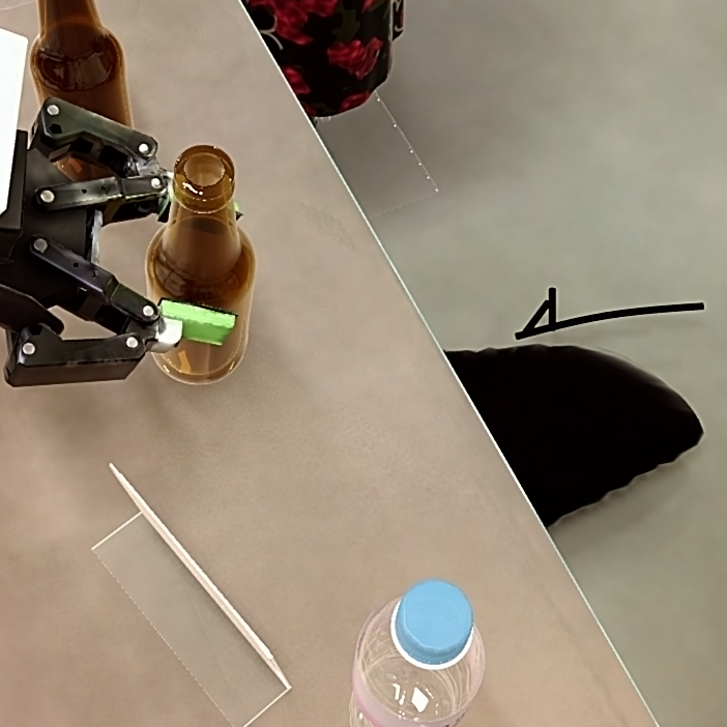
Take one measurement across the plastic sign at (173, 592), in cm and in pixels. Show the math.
Actual span ≈ 12.1 cm
Edges: (121, 526), (266, 708)
Span in the image = sqrt((266 - 121)^2 + (708 - 526)^2) = 233 px
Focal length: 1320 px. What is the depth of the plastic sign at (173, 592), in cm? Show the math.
Depth = focal length * actual span / span in the image = 1320 * 12.1 / 233 = 68.5 cm
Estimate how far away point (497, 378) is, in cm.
159.4
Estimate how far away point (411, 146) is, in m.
1.945
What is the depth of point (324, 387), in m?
0.752
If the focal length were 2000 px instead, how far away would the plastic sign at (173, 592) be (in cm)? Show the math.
Depth = focal length * actual span / span in the image = 2000 * 12.1 / 233 = 103.9 cm
